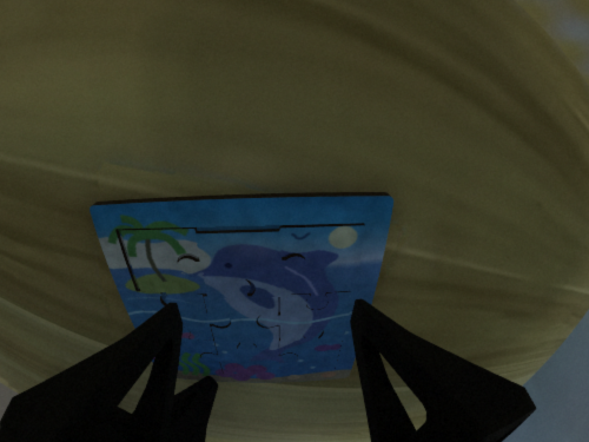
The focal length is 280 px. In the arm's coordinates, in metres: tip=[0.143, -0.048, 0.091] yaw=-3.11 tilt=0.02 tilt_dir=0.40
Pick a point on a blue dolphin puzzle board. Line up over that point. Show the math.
Blue dolphin puzzle board: at (159, 213)
Where the gripper would land: (266, 271)
Gap right in the picture ≈ -0.048 m
Gap up in the picture ≈ 0.031 m
Picture right, in the arm's axes = (cos(yaw), sin(yaw)) = (cos(-3.11), sin(-3.11)) = (-1.000, -0.032)
Picture up, in the arm's axes = (-sin(yaw), cos(yaw)) = (0.032, -1.000)
Move = gap right × picture right + gap up × picture up = -0.048 × (-1.000, -0.032) + 0.031 × (0.032, -1.000) = (0.049, -0.029) m
Goal = tip + move = (0.143, -0.048) + (0.049, -0.029) = (0.192, -0.077) m
Length of the move = √(0.049² + (-0.029)²) = 0.057 m
Lined up before moving (within 0.02 m)? 0.057 ≥ 0.02, so no
